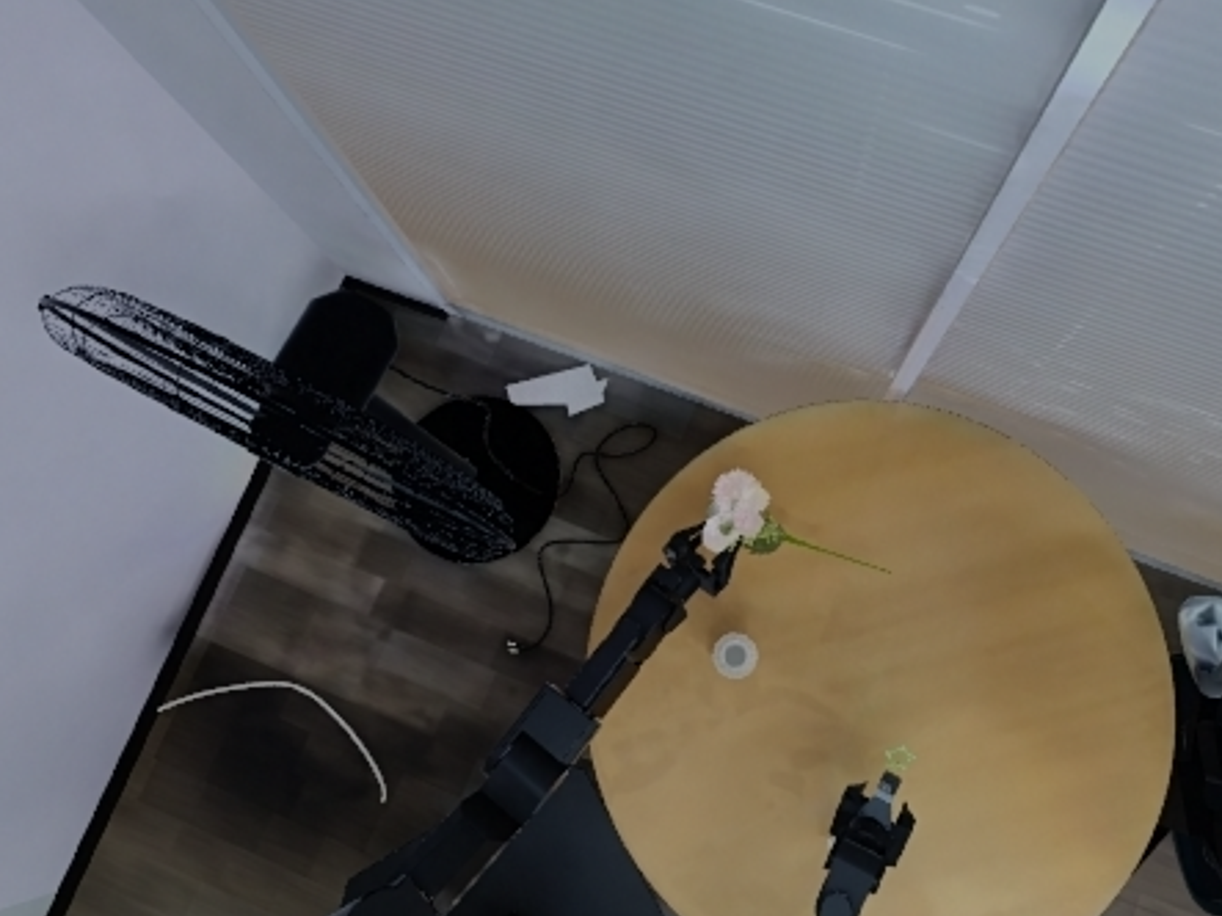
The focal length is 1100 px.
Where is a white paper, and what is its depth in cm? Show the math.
Location: (583, 395)
Edge pixels: (519, 405), (606, 382)
Size in pixels = sqrt((606 - 519)^2 + (405 - 382)^2) = 90 px
Real size: about 22.8 cm
Distance = focal length * real size / size in pixels = 1100 * 22.8 / 90 = 278.7 cm
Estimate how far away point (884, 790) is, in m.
1.50
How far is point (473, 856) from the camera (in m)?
1.49
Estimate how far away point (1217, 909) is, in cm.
198.8
